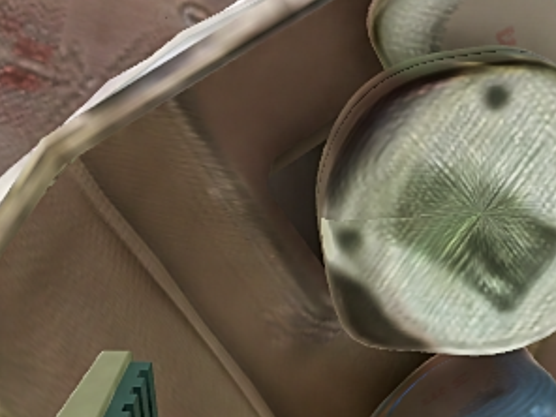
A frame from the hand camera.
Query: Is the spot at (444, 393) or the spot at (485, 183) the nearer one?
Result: The spot at (485, 183) sits closer.
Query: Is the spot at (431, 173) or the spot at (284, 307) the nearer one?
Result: The spot at (431, 173) sits closer.
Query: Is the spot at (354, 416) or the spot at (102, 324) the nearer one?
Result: The spot at (102, 324) sits closer.
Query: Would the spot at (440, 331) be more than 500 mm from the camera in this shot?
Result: No.
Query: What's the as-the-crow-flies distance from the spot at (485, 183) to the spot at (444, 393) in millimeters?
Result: 69 mm
